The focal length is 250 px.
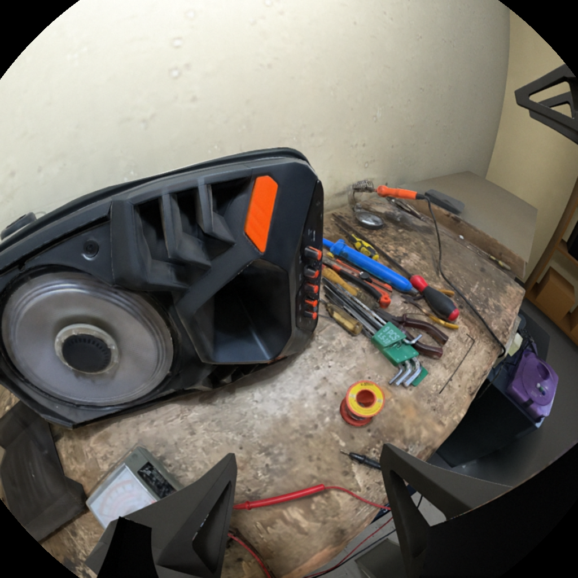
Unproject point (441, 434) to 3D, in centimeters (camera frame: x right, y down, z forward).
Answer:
(20.2, 19.4, 24.3)

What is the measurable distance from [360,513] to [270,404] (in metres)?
0.180

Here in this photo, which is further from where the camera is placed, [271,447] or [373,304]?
[373,304]

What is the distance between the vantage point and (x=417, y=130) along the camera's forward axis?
2.158 ft

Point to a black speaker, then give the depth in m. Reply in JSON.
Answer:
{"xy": [134, 252], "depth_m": 0.140}

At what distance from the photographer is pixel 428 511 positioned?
0.455 m

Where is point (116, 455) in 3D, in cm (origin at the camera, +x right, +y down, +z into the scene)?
(-23.0, 22.2, 21.8)

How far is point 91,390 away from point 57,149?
1.130 feet

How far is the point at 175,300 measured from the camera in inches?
7.05

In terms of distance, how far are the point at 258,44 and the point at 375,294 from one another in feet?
1.648

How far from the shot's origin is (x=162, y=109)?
277 mm

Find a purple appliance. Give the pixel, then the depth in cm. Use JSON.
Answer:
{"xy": [532, 387], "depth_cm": 36.5}

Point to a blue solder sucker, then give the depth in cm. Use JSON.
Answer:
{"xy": [355, 256], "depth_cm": 46.4}

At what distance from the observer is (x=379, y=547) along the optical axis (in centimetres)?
38.4

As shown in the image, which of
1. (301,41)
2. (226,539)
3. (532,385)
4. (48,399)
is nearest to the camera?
(226,539)

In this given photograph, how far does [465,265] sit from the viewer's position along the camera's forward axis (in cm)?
48.0

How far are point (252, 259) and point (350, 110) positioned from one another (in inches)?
21.22

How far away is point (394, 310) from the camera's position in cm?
39.7

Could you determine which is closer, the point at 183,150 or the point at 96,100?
the point at 96,100

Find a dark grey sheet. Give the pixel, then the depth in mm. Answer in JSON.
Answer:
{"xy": [46, 423], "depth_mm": 214}

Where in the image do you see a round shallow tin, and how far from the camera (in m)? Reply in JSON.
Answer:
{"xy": [367, 223], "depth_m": 0.580}

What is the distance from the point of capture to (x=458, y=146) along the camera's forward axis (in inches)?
35.55
